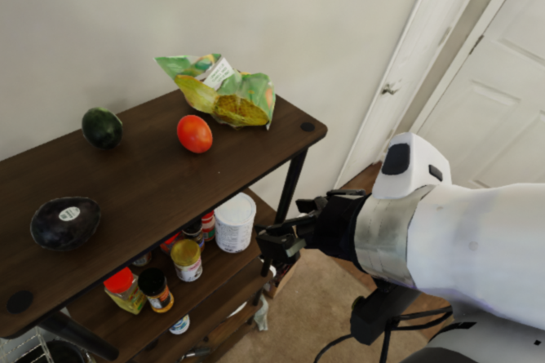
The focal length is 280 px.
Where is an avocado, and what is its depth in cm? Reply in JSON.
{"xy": [103, 126], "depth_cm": 44.3}
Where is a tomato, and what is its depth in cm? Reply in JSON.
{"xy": [187, 129], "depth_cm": 45.4}
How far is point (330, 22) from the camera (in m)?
0.97
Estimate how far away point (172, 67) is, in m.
0.51
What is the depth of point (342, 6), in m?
0.96
